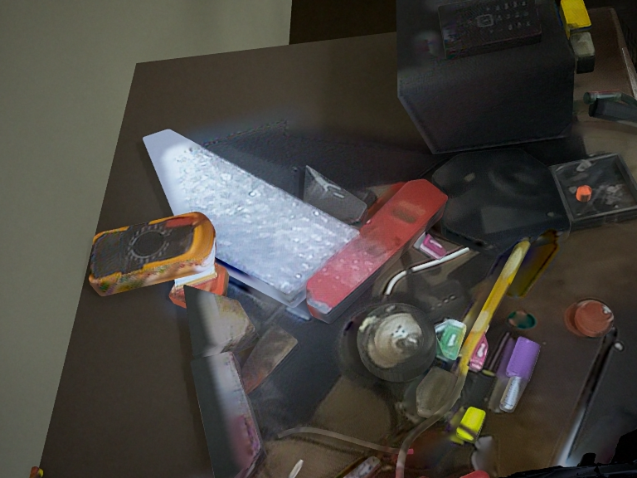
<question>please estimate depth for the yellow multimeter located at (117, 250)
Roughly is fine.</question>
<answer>71 centimeters</answer>
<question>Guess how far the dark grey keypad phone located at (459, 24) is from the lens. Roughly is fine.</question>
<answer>64 centimeters</answer>
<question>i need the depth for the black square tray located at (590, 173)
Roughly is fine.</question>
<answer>70 centimeters</answer>
